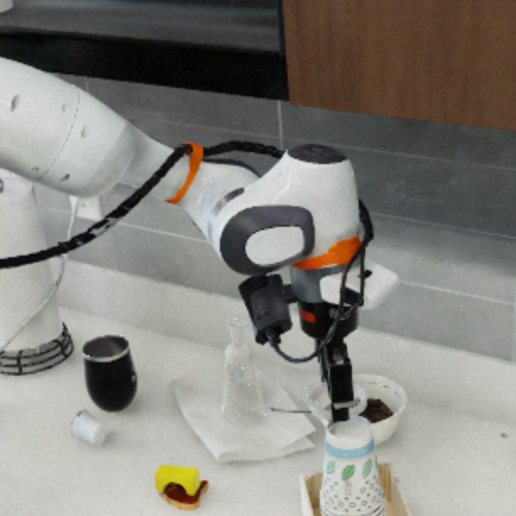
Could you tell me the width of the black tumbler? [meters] About 0.08 m.
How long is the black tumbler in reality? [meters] Approximately 0.13 m.
